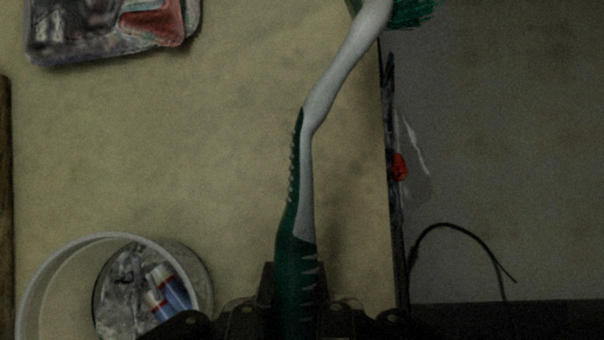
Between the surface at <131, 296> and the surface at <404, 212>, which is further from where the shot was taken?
The surface at <404, 212>
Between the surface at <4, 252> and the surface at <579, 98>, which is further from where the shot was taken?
The surface at <579, 98>
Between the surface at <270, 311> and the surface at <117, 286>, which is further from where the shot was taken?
The surface at <117, 286>
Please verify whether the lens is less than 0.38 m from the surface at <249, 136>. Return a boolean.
True
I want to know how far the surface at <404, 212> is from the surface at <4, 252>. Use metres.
1.066 m
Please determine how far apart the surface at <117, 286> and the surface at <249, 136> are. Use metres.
0.151 m
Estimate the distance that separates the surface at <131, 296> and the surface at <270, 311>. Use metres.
0.170 m
